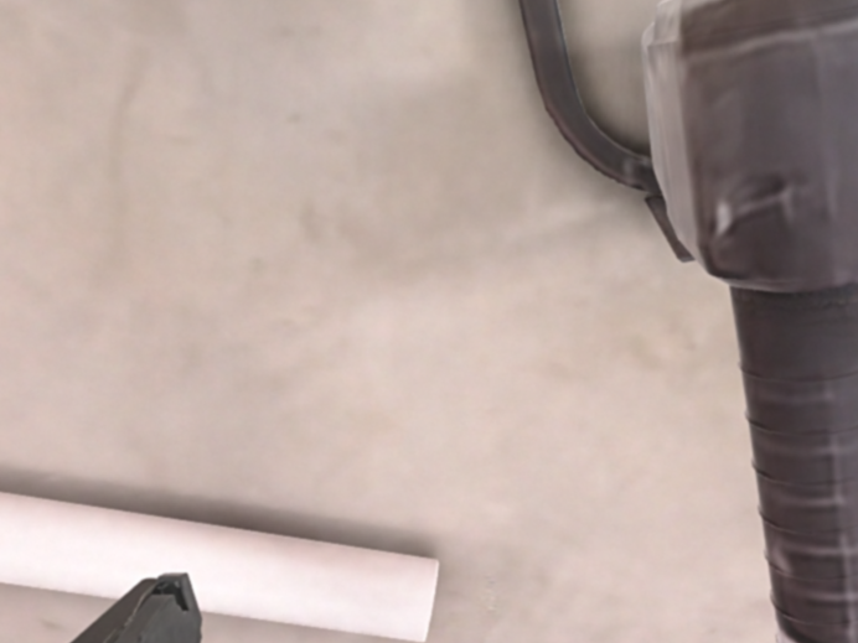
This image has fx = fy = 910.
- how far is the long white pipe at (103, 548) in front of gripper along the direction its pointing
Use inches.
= 5.7
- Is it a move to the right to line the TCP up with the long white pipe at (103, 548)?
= Nope.
